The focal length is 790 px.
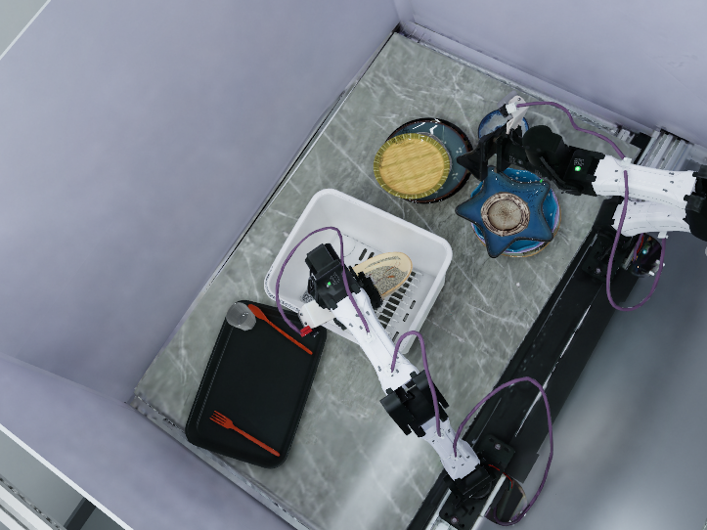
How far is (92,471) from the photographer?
1.039 meters

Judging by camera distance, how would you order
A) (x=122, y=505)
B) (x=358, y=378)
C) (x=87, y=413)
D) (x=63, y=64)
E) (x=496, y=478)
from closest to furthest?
1. (x=122, y=505)
2. (x=63, y=64)
3. (x=87, y=413)
4. (x=496, y=478)
5. (x=358, y=378)

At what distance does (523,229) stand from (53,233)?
97.6 cm

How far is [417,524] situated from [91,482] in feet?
2.859

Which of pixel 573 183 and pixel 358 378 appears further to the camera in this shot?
pixel 358 378

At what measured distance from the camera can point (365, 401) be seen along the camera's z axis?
176.8cm

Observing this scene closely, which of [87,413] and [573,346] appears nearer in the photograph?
[87,413]

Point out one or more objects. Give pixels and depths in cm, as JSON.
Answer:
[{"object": "blue star-shaped plate", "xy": [500, 201], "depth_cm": 179.9}, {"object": "yellow round plate", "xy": [419, 174], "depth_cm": 185.3}, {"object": "black tray", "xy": [249, 370], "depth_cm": 184.7}]

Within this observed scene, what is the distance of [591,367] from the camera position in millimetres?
1679

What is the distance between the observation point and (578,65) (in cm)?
182.4

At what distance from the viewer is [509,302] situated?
1767 millimetres

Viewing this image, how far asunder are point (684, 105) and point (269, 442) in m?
1.183

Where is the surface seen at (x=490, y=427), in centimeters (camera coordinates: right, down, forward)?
(29.2, 34.7, 168.8)

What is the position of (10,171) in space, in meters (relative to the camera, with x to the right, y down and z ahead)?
(-0.543, -0.148, 1.280)

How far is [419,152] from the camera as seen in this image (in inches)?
73.95

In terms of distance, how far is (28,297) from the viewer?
1461 millimetres

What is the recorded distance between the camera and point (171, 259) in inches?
69.98

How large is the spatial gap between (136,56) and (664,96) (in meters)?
1.120
